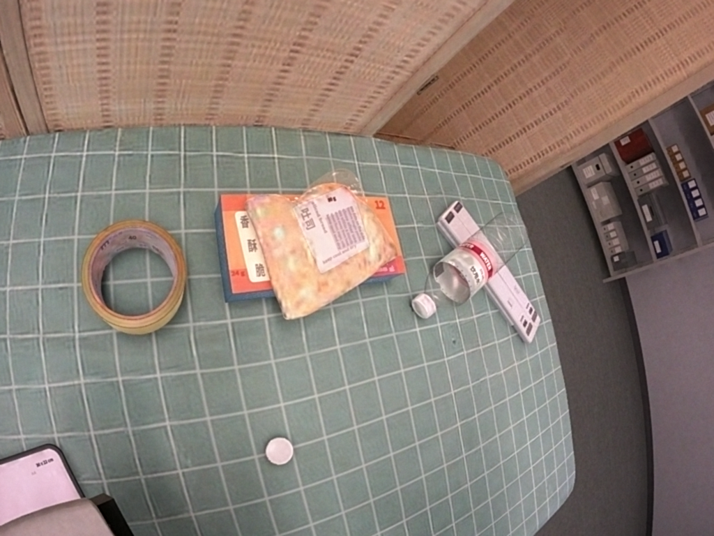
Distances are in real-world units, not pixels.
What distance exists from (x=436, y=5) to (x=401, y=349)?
15.62 inches

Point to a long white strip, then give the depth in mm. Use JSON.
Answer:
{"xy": [515, 303], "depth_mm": 545}

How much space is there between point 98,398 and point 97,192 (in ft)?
0.669

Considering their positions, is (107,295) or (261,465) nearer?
(107,295)

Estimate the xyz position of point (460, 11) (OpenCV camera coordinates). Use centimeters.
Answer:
(11.2, -27.7, 30.4)

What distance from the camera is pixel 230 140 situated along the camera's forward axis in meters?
0.389

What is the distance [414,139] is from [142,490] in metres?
0.980

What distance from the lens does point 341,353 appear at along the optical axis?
0.386 meters

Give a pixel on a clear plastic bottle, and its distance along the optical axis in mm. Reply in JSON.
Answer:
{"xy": [452, 271], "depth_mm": 430}

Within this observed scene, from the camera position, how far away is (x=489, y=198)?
61.6 centimetres

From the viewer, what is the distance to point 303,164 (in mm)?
432

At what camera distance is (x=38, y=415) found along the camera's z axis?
21.1cm

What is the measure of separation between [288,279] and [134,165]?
0.217 m

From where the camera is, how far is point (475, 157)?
0.635m

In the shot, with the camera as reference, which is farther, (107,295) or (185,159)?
(185,159)

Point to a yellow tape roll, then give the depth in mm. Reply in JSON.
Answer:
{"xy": [93, 270], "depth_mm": 245}

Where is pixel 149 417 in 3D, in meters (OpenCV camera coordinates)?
(-0.191, 0.137, 0.269)

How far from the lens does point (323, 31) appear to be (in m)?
0.308

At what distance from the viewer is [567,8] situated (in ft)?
1.624

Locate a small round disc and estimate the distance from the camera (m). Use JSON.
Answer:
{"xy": [277, 447], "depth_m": 0.315}
